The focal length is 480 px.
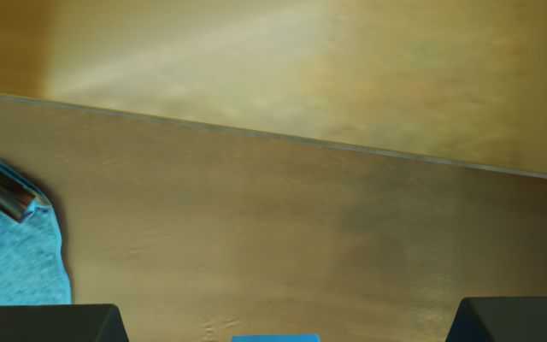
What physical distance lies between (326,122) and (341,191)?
5.10 inches

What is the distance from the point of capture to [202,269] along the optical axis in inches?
9.62

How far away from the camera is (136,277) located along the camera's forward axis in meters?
0.24

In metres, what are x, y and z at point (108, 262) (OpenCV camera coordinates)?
(-0.083, 0.046, 0.243)

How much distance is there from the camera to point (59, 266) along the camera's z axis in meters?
0.24

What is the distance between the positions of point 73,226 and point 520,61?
0.693 feet

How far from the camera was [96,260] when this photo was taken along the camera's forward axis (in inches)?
9.57

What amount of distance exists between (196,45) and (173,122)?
0.84 inches

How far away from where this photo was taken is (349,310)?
0.25 m

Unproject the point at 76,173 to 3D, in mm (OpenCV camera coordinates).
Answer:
(-100, 1, 243)

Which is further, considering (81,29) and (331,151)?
(331,151)

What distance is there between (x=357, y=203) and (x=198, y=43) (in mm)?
149

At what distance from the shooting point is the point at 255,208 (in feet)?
0.80

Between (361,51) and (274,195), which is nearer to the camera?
(361,51)

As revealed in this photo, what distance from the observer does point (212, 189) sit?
245 millimetres

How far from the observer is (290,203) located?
0.24 meters

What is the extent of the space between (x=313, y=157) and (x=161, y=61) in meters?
0.14

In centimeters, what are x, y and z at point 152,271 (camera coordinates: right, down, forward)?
(-6.1, 5.1, 24.4)

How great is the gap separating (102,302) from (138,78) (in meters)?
0.16

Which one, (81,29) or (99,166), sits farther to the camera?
(99,166)

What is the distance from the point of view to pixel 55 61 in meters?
0.12
